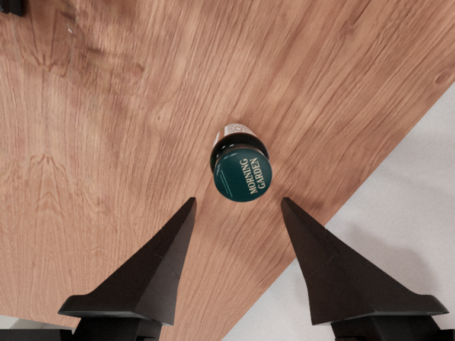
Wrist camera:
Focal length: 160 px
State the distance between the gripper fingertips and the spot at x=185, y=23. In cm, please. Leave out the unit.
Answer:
17.8
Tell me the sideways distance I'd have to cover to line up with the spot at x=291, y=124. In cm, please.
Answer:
right by 6.9
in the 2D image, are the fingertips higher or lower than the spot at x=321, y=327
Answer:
higher
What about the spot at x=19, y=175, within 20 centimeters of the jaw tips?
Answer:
nope
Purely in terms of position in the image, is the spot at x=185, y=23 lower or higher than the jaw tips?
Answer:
higher
